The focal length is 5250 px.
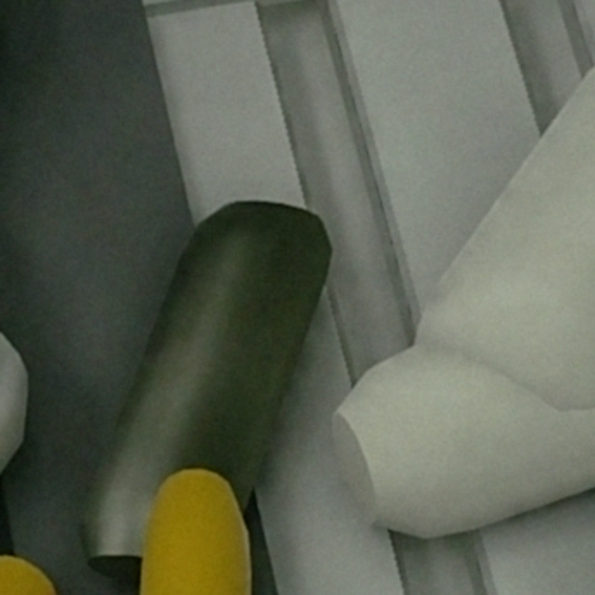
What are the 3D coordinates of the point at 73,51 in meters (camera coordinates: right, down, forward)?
(-0.028, -0.031, 0.651)

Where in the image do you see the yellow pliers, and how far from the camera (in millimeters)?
(161, 495), 578 millimeters

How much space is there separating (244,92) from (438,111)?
24 millimetres

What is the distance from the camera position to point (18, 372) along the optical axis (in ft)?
1.907

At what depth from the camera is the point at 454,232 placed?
0.628 m

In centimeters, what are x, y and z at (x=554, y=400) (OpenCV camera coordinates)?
(2.9, 1.1, 58.3)

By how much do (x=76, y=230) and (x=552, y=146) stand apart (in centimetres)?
6.2

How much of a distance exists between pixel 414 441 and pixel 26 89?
0.091m

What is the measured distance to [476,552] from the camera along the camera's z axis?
0.591 metres

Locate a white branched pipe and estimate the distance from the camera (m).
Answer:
[507, 376], 0.583 m

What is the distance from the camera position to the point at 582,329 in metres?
0.582

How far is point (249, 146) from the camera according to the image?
641mm

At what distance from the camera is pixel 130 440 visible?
1.934ft

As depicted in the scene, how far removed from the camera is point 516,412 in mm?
582

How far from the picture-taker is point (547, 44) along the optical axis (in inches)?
26.16
